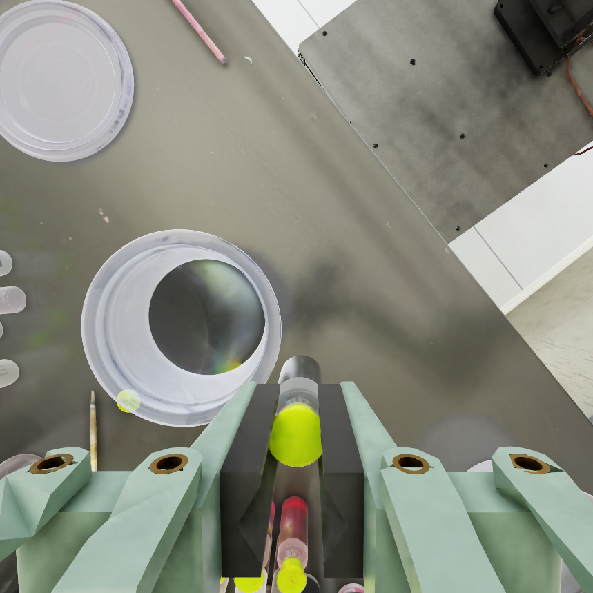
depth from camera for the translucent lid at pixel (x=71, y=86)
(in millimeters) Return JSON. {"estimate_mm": 234}
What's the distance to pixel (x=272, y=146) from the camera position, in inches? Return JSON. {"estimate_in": 9.2}
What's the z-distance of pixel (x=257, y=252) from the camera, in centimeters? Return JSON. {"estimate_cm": 23.9}
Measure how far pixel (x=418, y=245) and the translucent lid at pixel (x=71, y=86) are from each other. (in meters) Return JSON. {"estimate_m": 0.252}
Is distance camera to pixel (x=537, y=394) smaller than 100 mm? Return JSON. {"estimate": false}
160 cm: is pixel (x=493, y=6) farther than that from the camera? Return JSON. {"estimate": false}
